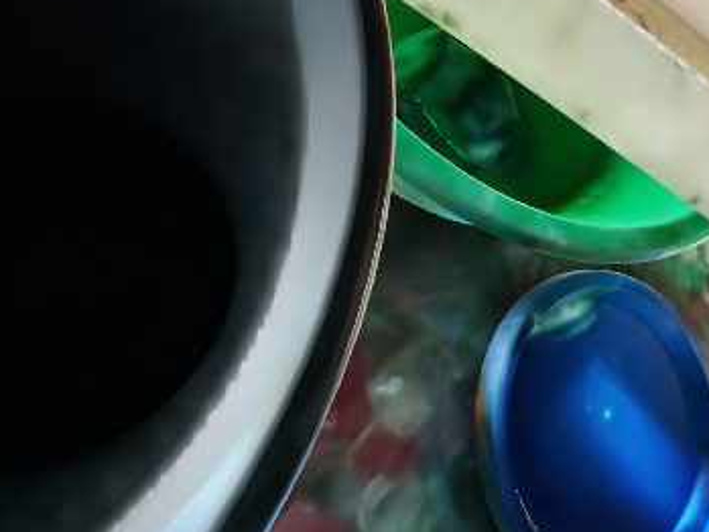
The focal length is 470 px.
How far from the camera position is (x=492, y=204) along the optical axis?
16.8 cm

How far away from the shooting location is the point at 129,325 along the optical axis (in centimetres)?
22.3

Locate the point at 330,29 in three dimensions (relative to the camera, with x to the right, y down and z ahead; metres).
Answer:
(-0.003, -0.035, 0.064)

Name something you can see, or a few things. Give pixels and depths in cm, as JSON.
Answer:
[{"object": "dark blue disc", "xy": [567, 392], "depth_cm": 28.7}]

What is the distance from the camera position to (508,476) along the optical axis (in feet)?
0.843

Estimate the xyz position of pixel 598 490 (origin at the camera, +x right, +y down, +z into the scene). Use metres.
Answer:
(0.148, 0.126, 0.286)

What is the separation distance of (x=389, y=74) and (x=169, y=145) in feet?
0.671

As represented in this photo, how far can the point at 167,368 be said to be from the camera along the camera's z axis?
22.6cm

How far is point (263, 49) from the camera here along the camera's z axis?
3.94 inches

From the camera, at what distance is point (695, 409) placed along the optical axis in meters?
0.313

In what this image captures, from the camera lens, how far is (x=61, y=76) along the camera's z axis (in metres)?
0.201

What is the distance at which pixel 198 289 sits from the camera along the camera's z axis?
0.760 feet
